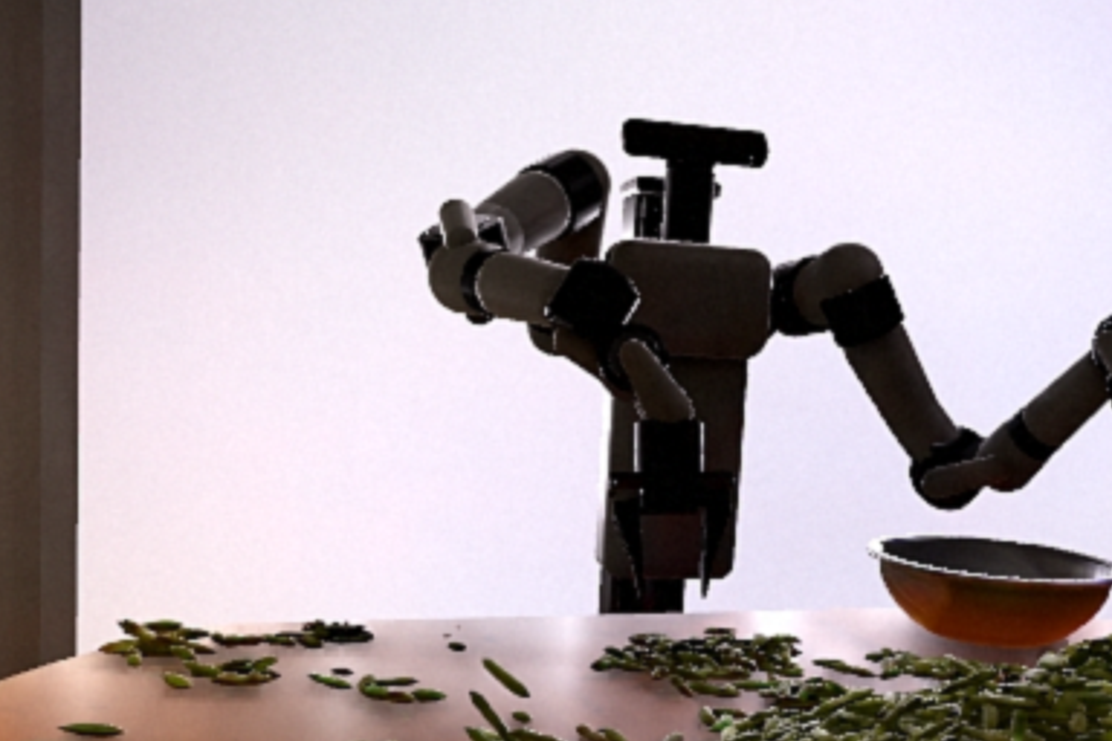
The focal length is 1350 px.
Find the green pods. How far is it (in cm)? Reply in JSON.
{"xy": [236, 670], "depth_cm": 96.8}
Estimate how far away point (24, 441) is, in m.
2.424
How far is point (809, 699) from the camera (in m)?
1.002
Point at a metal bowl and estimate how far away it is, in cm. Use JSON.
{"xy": [1023, 606], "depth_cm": 120.2}
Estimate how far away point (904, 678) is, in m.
1.115
